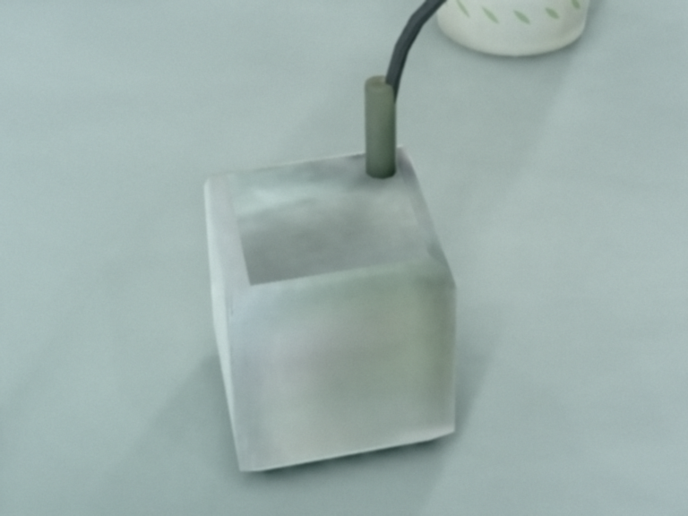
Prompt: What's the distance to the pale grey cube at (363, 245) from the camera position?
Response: 520 mm

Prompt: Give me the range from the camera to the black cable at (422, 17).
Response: 521 mm

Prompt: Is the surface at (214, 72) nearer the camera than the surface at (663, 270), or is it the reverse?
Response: the surface at (663, 270)

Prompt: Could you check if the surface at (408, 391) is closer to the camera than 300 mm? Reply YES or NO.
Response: NO

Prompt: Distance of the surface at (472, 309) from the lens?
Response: 601 mm

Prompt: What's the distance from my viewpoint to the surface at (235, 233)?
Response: 526 mm

